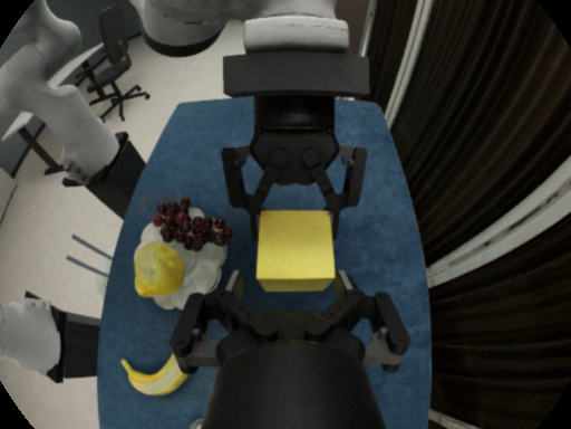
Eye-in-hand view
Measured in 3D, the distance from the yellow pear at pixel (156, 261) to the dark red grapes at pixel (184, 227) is 6.5cm.
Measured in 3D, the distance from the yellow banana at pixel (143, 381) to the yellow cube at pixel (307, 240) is 33.4cm.
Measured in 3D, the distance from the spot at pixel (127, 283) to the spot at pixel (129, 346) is 11.8cm.
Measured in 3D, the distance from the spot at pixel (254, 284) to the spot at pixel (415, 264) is 27.7cm.
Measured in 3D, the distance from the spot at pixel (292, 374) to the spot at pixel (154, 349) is 35.6cm.
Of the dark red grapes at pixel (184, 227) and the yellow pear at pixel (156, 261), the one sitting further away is the dark red grapes.
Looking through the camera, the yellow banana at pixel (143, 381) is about 23.4cm away.
